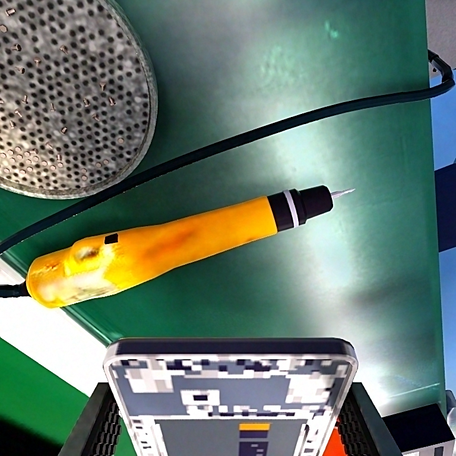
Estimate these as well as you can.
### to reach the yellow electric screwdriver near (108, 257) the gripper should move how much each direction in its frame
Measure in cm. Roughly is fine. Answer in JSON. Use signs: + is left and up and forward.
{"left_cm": 8, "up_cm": 1, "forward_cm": 10}

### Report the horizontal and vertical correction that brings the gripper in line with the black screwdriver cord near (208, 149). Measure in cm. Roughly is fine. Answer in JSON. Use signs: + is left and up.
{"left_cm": 1, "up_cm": 8}

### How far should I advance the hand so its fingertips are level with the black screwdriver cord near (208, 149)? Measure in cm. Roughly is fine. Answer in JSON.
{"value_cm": 8}

